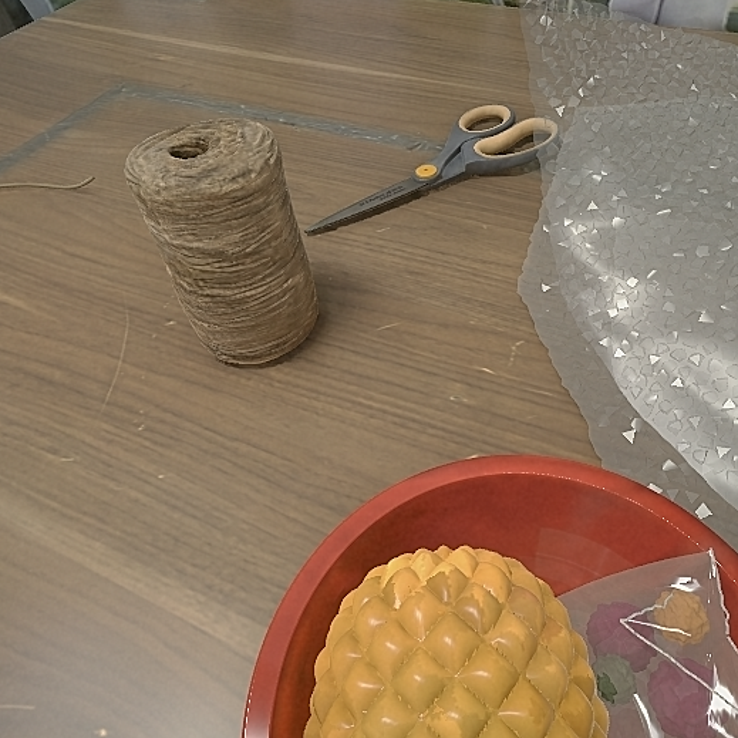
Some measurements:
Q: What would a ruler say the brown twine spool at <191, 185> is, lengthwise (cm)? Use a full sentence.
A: Based on the photo, the length of the brown twine spool at <191, 185> is estimated at 11.9 centimeters.
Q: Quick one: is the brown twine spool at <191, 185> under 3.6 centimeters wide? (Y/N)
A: N.
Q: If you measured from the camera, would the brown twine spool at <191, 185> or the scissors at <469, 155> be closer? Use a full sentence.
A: Of the brown twine spool at <191, 185> and the scissors at <469, 155>, the one in front from the camera's view is the brown twine spool.
